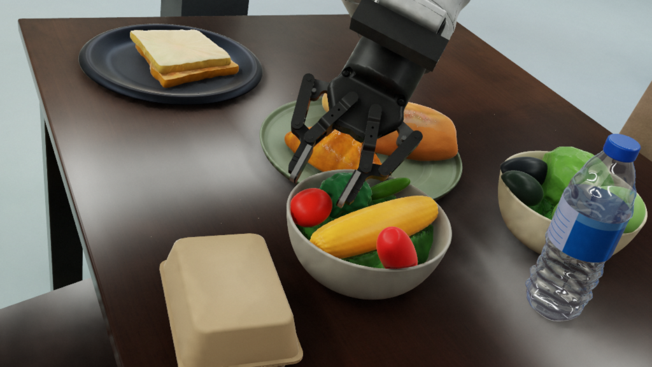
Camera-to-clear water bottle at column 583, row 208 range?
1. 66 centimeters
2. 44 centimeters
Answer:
1
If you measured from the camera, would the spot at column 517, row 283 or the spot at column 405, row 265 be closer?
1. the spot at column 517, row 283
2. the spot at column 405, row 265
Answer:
2
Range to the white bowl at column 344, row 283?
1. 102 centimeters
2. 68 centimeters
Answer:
2
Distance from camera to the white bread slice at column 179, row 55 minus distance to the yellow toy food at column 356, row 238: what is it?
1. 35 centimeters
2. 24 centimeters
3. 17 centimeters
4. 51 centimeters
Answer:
1
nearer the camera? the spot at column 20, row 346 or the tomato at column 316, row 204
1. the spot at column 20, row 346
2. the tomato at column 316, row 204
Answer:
2
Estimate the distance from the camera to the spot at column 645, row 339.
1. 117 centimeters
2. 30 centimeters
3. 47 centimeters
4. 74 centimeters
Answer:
4
